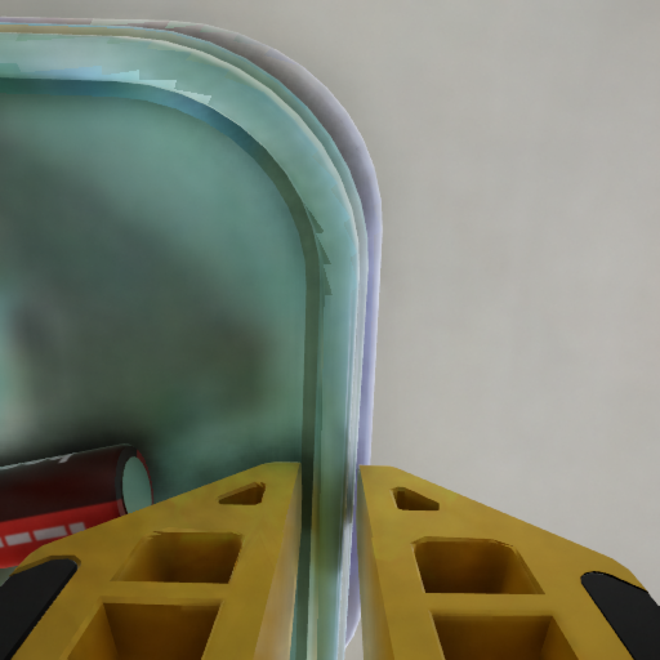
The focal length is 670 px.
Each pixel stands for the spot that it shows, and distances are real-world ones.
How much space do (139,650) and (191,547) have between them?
0.040ft

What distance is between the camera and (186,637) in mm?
64

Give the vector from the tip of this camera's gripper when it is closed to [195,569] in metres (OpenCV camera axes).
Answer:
(-0.015, 0.004, -0.020)

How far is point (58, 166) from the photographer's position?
8.2 centimetres

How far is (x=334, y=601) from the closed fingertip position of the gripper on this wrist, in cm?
1.6

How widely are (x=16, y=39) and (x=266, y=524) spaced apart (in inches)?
2.33

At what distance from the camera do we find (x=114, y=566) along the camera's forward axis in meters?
0.066

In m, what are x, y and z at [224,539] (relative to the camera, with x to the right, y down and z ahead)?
(-0.012, 0.023, 0.074)

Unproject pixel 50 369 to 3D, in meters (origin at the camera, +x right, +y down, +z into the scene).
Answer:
(-0.038, 0.005, 0.092)

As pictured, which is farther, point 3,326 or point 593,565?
point 3,326

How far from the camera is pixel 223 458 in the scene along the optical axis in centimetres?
9.6

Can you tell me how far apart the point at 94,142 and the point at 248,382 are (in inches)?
1.43

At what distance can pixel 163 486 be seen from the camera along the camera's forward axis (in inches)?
3.86

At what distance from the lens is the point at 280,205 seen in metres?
0.084

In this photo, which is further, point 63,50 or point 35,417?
point 35,417

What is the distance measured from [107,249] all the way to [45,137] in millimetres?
15

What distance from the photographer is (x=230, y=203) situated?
0.274ft

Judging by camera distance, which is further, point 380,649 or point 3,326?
point 3,326

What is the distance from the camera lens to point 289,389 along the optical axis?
0.093m

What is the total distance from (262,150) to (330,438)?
0.123 ft

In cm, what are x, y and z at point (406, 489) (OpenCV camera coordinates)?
(1.0, 2.0, 8.4)

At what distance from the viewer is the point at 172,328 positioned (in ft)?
0.293

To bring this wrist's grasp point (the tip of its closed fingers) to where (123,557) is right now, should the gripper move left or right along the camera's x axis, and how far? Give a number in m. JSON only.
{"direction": "left", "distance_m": 0.020}

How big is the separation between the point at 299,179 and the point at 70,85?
0.097ft
